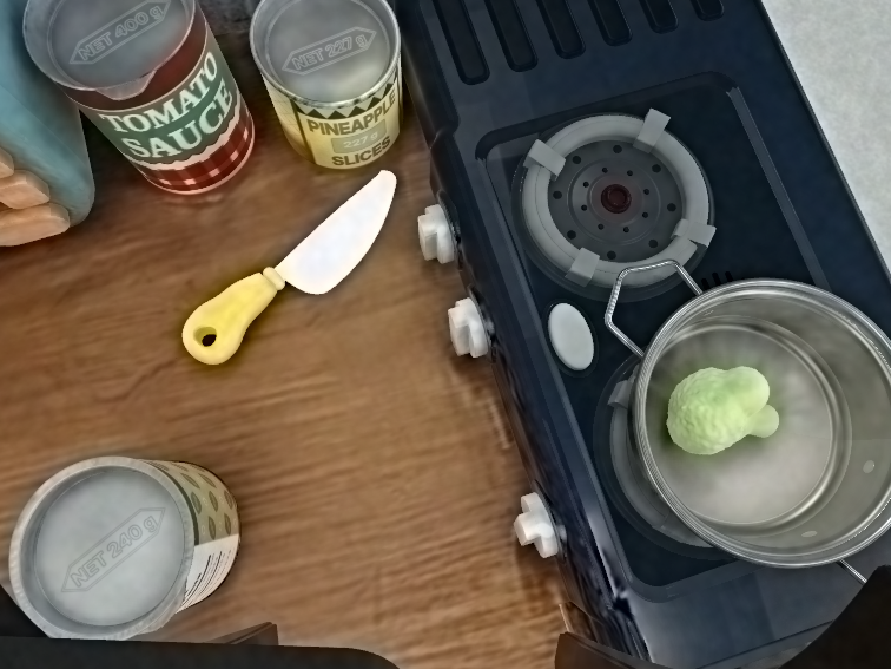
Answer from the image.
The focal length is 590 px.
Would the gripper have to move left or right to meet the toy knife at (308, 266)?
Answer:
left
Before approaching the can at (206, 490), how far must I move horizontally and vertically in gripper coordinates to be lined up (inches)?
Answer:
left 3.6, down 0.9
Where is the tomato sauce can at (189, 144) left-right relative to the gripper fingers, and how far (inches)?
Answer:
left 4.2
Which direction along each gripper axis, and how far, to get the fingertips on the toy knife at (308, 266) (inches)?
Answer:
left 2.3, up 2.0, forward 6.8
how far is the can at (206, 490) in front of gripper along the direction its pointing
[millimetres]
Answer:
93
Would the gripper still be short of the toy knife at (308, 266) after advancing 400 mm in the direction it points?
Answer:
nope
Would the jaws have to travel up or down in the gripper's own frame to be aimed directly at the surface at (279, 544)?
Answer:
down
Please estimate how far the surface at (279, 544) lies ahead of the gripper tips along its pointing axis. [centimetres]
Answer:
10.1
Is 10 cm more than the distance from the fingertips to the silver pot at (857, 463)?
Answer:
nope
